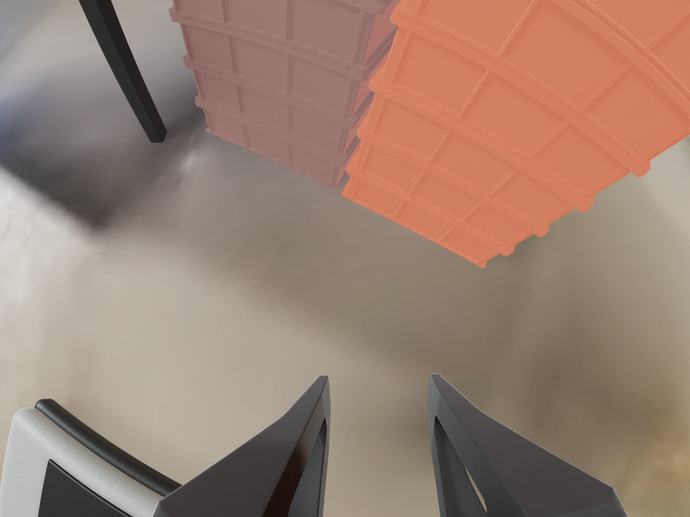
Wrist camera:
- gap between jaw tips and point (492, 66)?
- 40.3 cm
- Tell me how the hand must move, in its own frame, to be at point (486, 90).
- Right by 15.3 cm, then up by 13.8 cm, then forward by 37.9 cm
- how much further forward from the gripper tips to point (480, 55)
- 33.8 cm
